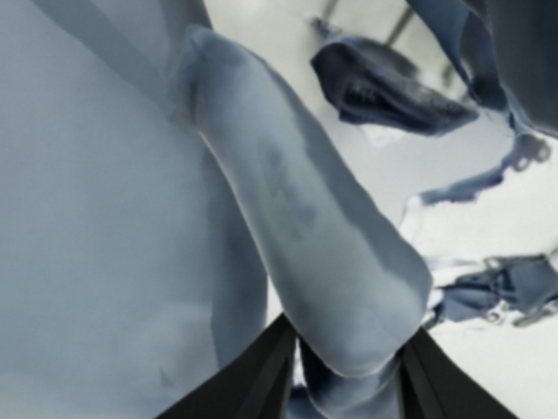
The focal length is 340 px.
What is the depth value of the point at (x=90, y=365)? Answer: 14.2cm
Measure how far the point at (x=90, y=365) and the point at (x=264, y=147) are from each other. Answer: 12.3cm
The point at (x=306, y=381) to the point at (x=138, y=131), how far? Answer: 11.3cm
